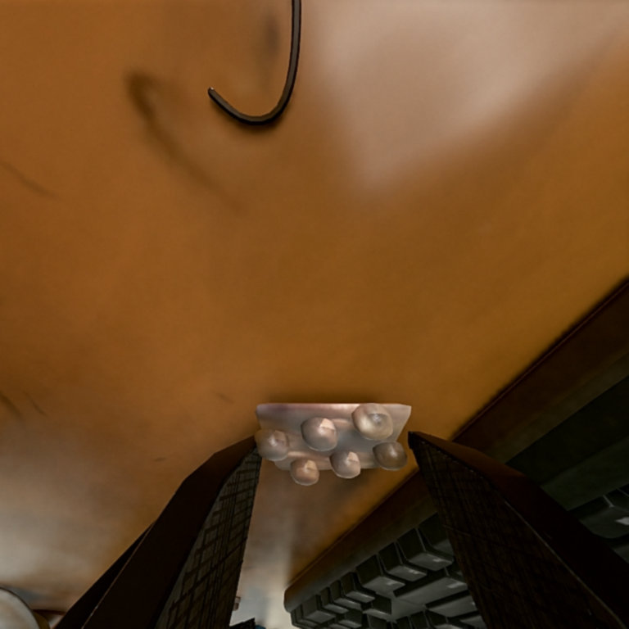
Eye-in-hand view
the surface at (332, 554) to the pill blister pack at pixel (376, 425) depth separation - 8.3 centimeters
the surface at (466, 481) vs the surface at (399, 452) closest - the surface at (466, 481)
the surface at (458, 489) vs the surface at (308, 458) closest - the surface at (458, 489)
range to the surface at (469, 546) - 4.0 centimeters
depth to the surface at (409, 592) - 10.3 centimeters
